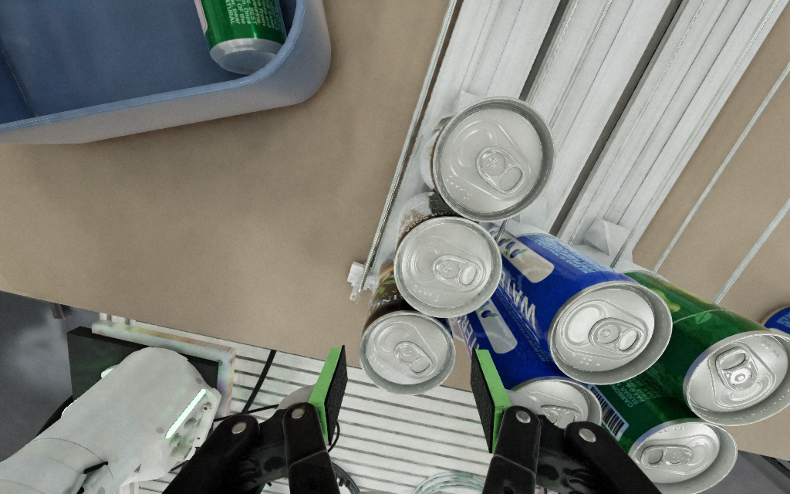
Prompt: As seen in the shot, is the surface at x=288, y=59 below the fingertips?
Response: no

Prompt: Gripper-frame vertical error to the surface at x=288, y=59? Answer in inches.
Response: 6.0 in up

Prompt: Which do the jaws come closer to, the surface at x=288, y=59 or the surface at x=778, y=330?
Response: the surface at x=288, y=59

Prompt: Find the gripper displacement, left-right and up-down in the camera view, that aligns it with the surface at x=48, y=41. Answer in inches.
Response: 11.2 in left; 7.6 in up

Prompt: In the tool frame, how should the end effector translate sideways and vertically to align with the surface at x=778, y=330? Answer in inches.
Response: 13.3 in right; 1.8 in down

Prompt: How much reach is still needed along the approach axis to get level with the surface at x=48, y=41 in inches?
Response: 4.7 in

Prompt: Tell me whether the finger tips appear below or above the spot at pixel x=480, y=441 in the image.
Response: above

